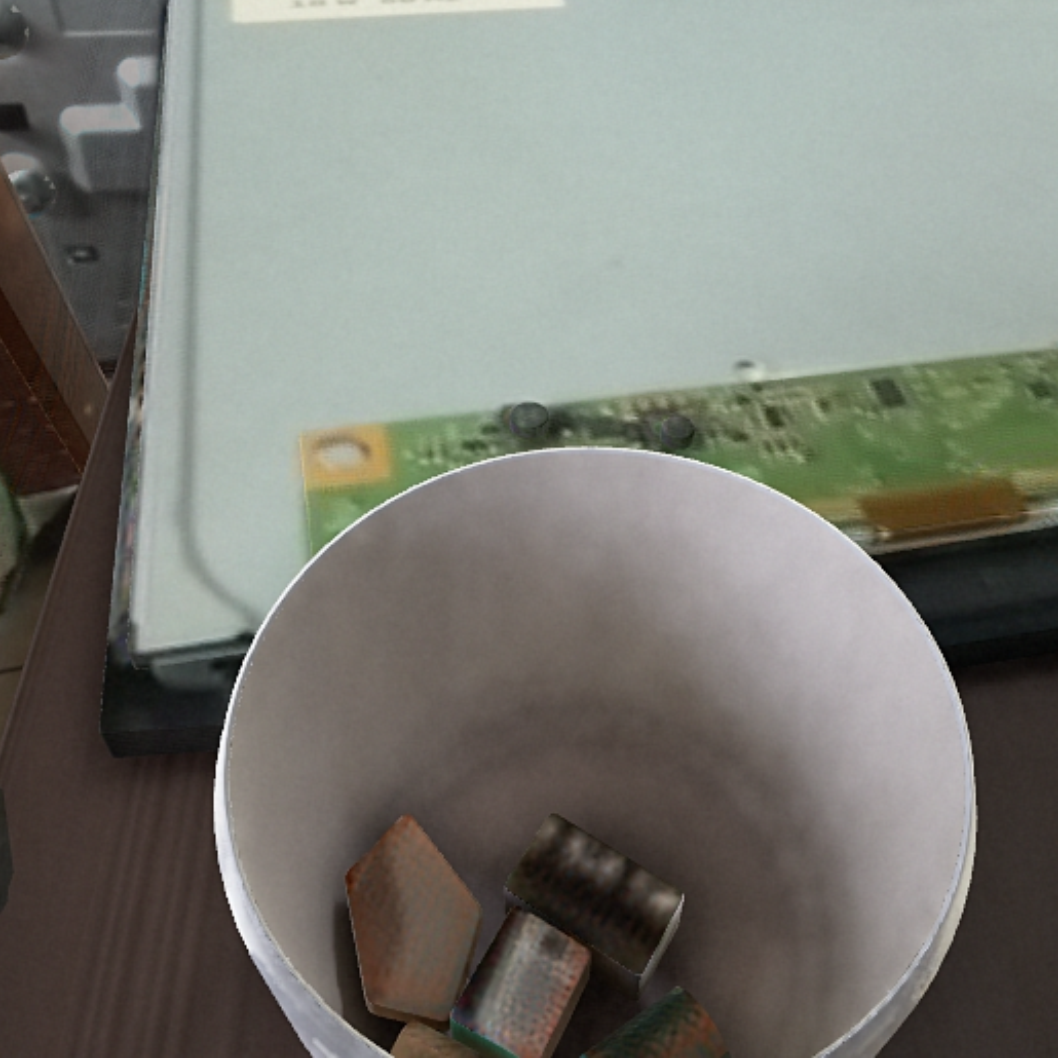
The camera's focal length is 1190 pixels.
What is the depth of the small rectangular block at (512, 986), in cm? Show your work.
Physical span: about 1.3 cm
Edges: (476, 966), (568, 1019)
Span in the image = sqrt((568 - 476)^2 + (1019 - 966)^2) = 106 px
Distance = focal length * physical span / span in the image = 1190 * 1.3 / 106 = 14.6 cm
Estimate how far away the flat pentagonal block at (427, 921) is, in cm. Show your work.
Physical span: about 1.6 cm
Edges: (353, 935), (482, 912)
Span in the image = sqrt((482 - 353)^2 + (935 - 912)^2) = 131 px
Distance = focal length * physical span / span in the image = 1190 * 1.6 / 131 = 14.5 cm
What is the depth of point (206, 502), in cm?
19.8
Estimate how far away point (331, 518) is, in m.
0.196
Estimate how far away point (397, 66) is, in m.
0.308
